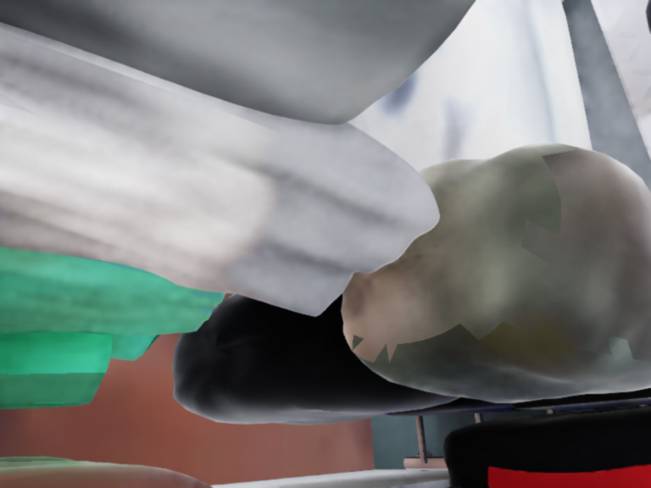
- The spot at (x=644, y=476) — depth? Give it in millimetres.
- Close to 475 millimeters.
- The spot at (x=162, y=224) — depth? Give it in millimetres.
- Close to 242 millimeters.
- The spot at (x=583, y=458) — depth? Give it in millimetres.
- Close to 533 millimeters.
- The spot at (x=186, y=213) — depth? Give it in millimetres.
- Close to 239 millimeters.
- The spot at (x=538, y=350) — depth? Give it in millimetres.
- Close to 325 millimeters.
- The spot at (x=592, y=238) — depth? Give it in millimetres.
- Close to 315 millimeters.
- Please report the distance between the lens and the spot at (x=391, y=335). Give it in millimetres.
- Approximately 364 millimeters.
